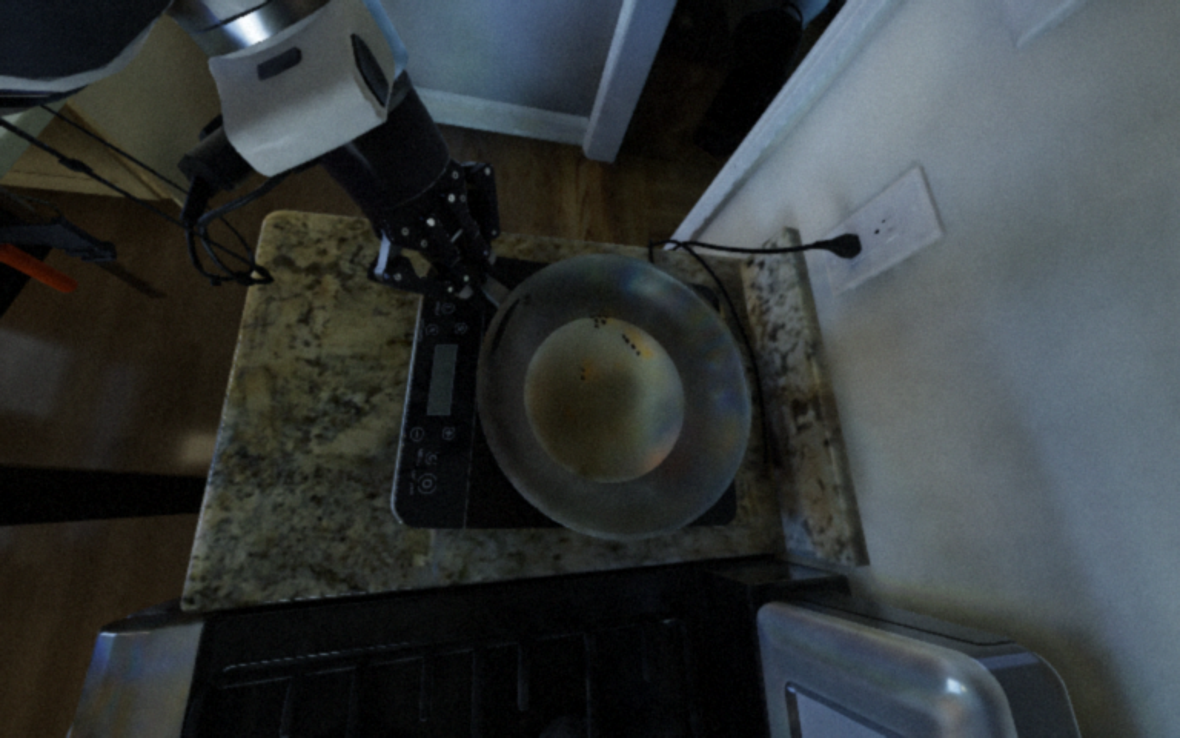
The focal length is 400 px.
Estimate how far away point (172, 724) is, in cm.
32.9
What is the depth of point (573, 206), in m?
1.669
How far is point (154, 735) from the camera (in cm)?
32.5
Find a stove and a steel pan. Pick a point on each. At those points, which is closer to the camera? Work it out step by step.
Stove: pixel (467, 644), depth ≈ 39.5 cm
Steel pan: pixel (658, 377), depth ≈ 44.4 cm
Depths: 39.5 < 44.4
Closer to the camera: stove
